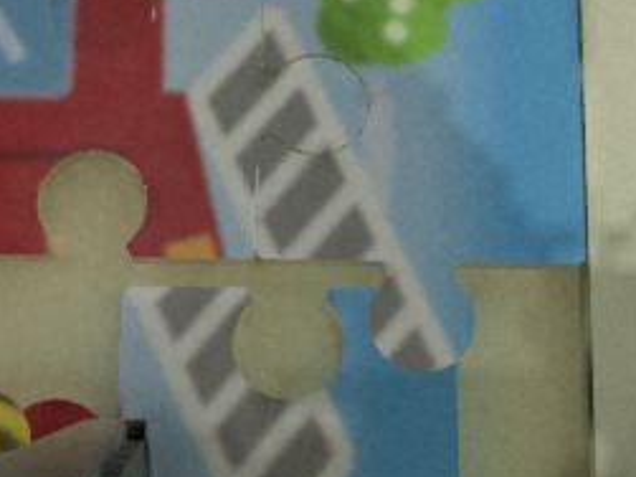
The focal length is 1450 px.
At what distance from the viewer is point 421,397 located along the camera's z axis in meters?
0.128

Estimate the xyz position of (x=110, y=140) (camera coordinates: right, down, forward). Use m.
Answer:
(-0.019, -0.009, 0.134)

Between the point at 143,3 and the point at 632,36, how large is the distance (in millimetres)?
46

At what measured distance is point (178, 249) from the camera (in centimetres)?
13.1

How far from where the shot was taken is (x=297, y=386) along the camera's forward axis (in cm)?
13.0

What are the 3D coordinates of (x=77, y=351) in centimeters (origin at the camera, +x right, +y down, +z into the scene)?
(-2.2, 1.0, 13.1)

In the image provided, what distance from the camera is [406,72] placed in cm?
13.6

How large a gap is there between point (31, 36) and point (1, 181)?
0.047 ft

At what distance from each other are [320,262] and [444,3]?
28mm

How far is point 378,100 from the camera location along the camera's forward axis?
13.5 cm

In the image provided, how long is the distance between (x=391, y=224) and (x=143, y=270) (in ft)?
0.076

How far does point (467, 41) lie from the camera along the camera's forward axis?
13.7 centimetres

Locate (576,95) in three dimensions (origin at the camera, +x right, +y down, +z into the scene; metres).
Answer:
(0.024, -0.013, 0.135)

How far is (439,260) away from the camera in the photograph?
0.131m

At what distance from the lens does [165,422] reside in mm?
127

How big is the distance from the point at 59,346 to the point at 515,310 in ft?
0.136

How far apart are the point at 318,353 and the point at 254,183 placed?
0.016 meters

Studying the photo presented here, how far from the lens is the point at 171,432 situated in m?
0.127
